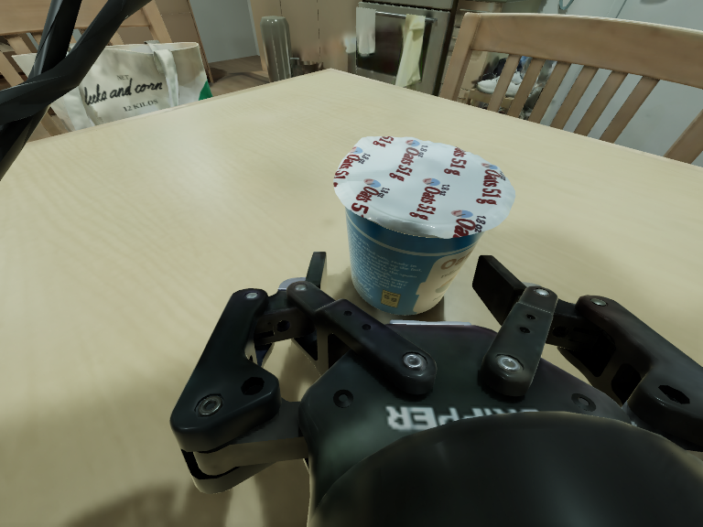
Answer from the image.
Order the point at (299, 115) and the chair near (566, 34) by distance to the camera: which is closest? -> The point at (299, 115), it seems.
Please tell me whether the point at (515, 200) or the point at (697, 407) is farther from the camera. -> My answer is the point at (515, 200).
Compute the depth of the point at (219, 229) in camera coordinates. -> Depth: 24.3 centimetres.
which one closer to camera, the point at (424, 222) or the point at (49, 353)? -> Going with the point at (424, 222).
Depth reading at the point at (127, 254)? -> Roughly 22.0 centimetres from the viewpoint.
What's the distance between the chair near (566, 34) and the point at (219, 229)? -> They're about 69.6 centimetres apart.
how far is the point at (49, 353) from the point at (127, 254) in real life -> ~8.3 centimetres
